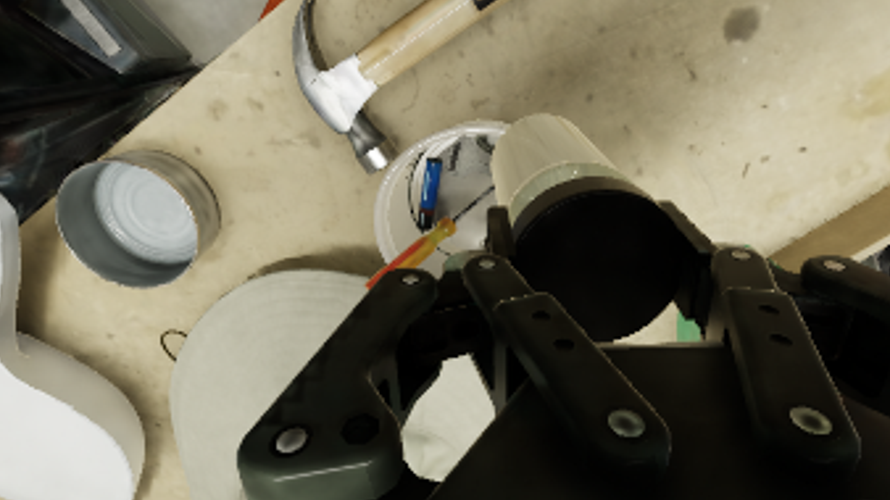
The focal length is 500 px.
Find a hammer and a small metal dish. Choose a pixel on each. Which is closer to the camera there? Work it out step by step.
Hammer: at (425, 35), depth ≈ 27.5 cm
Small metal dish: at (111, 219), depth ≈ 33.7 cm
Compare the depths: 27.5 < 33.7
Answer: hammer
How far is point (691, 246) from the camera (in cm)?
13.1
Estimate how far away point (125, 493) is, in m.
0.43
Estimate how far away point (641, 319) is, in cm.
14.4
